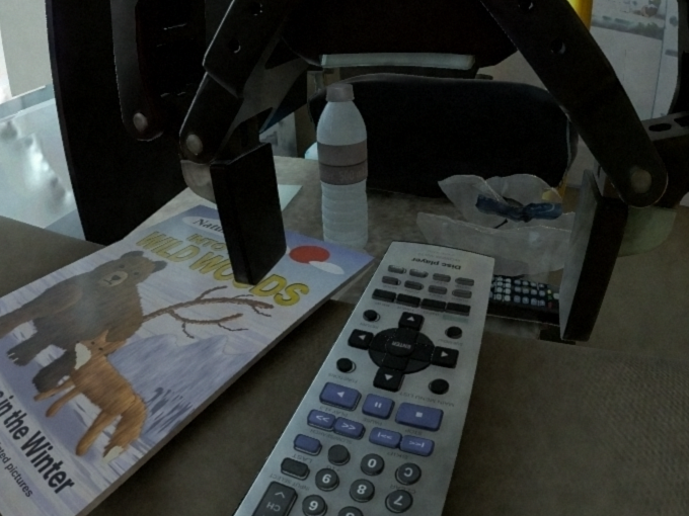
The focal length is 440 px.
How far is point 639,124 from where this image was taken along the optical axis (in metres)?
0.062

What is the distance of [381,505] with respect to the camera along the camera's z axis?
10.4cm

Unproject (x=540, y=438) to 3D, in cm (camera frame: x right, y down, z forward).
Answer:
(7.3, 6.9, 14.4)

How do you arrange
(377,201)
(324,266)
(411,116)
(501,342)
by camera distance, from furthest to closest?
(377,201) → (411,116) → (324,266) → (501,342)

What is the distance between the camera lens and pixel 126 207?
366 millimetres

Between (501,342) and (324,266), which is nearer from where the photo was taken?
(501,342)

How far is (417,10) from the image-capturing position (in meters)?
0.069

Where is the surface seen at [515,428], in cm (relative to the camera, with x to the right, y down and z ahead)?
(6.4, 6.6, 15.1)

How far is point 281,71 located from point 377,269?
116mm

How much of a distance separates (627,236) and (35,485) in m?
0.184

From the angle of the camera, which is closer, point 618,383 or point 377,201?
point 618,383

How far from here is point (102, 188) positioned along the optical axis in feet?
1.084

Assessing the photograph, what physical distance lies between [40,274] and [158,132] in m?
0.202

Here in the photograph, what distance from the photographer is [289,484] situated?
0.110 metres

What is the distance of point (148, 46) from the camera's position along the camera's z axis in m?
0.093

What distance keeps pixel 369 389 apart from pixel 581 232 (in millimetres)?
83

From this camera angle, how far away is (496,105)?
1.872 ft
